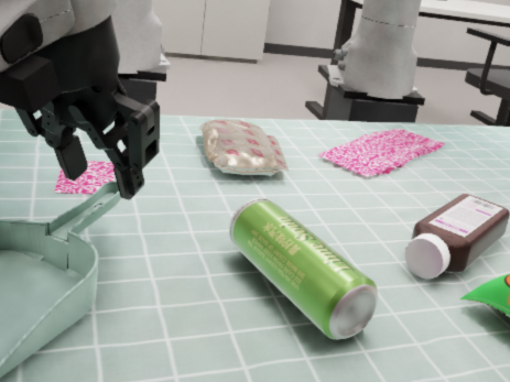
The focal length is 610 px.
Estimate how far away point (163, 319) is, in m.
0.46
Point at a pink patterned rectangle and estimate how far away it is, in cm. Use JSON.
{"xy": [336, 155], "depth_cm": 84.3}
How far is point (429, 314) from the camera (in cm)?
52.9
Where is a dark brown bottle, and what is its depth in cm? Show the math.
Pixel: (468, 235)
Edges: (442, 206), (484, 252)
Span in the image = √((484 - 442)² + (252 - 206)²) = 62 px
Physical span ≈ 6.5 cm
Distance = focal length × physical span / span in the image = 610 × 6.5 / 62 = 64.0 cm
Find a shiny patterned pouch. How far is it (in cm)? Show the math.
Pixel: (253, 148)
Edges: (203, 145), (280, 148)
Span in the image = √((280 - 203)² + (148 - 145)²) = 77 px
Physical span ≈ 9.8 cm
Distance = focal length × physical span / span in the image = 610 × 9.8 / 77 = 77.6 cm
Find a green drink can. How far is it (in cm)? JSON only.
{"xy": [334, 312], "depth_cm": 44.8}
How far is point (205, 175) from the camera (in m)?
0.72
